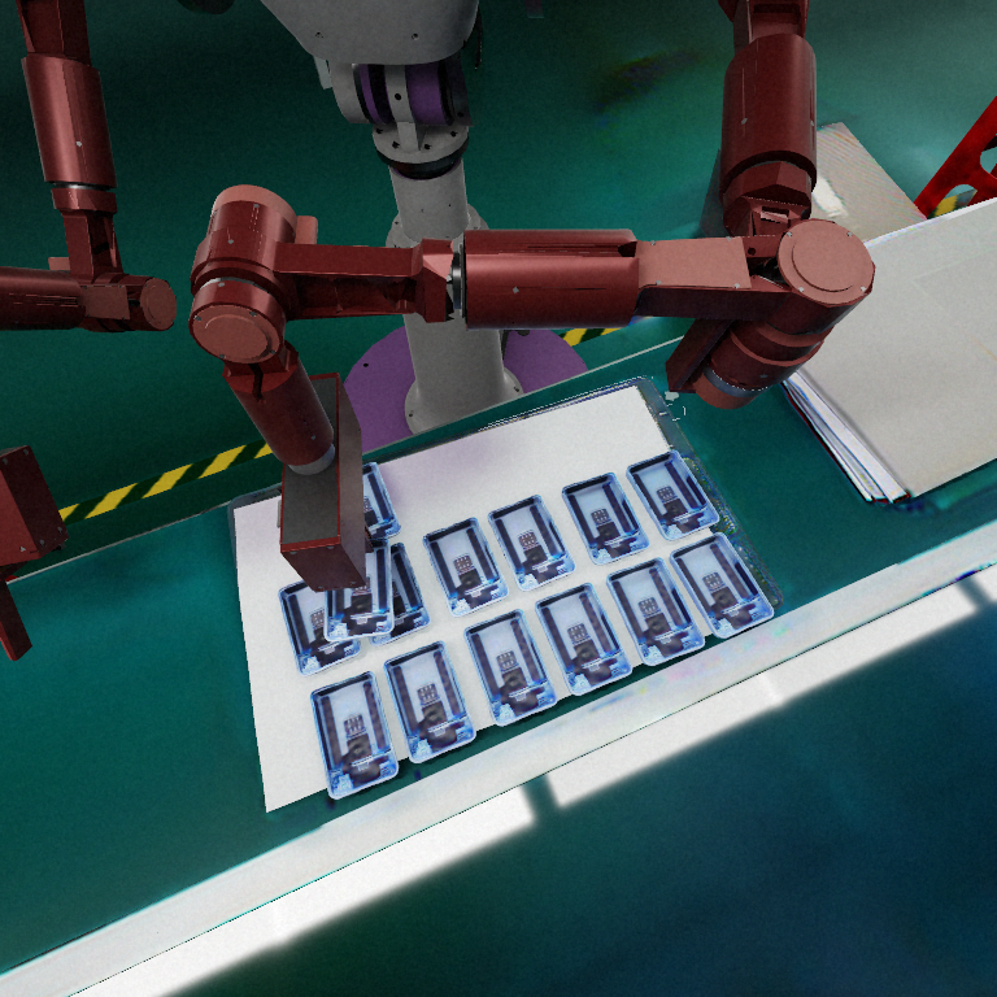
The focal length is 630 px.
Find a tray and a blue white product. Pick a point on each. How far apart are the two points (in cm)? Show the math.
Tray: at (649, 396), depth ≈ 76.9 cm
Blue white product: at (587, 504), depth ≈ 69.7 cm
Offset across the image ≈ 15.8 cm
Depth offset = 76.9 - 69.7 = 7.2 cm
Straight-line distance = √(offset across the image² + depth offset²) = √(15.8² + 7.2²) = 17.4 cm
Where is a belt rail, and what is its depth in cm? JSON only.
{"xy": [678, 680], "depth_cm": 60.3}
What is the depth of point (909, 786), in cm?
55.4
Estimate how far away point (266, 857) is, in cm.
54.8
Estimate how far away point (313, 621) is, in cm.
64.7
